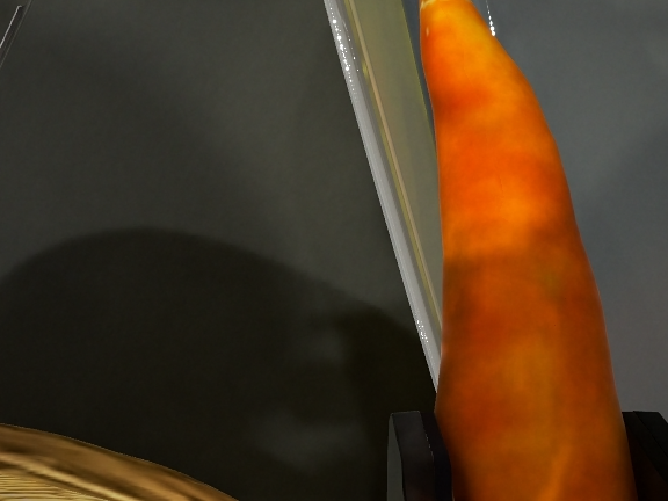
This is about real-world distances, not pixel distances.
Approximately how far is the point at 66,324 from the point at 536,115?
0.120 metres

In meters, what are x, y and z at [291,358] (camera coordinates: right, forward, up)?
(-0.010, 0.246, -0.025)

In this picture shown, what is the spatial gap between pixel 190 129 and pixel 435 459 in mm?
108

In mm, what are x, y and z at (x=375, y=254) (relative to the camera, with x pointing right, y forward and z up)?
(9, 240, -1)

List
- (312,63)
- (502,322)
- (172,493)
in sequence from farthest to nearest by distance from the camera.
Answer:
(312,63)
(172,493)
(502,322)

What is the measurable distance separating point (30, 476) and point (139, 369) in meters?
0.067

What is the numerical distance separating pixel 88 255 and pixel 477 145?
0.102m

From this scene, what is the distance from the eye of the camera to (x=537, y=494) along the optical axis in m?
0.150

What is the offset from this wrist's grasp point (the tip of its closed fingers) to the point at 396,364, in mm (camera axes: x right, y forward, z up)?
(-15, 75, 10)

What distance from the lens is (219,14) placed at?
0.225 m

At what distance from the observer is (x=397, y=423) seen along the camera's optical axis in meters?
0.162

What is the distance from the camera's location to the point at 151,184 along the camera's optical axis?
23.4cm

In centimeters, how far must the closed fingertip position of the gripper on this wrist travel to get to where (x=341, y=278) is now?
8.0

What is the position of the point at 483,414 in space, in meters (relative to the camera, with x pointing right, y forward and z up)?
(0.022, 0.157, -0.024)

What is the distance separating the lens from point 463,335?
0.542 feet

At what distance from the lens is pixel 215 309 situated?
9.53 inches

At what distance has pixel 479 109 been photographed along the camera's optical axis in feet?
0.582

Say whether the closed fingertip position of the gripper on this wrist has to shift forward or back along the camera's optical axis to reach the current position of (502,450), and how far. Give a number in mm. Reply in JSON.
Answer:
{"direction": "back", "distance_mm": 19}

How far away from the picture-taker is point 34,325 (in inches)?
9.52

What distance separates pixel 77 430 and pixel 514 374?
0.128m

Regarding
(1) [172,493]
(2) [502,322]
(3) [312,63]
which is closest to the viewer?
(2) [502,322]

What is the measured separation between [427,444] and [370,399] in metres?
0.095

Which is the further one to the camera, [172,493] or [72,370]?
[72,370]

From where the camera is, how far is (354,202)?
0.237 m

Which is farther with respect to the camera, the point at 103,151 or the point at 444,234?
the point at 103,151
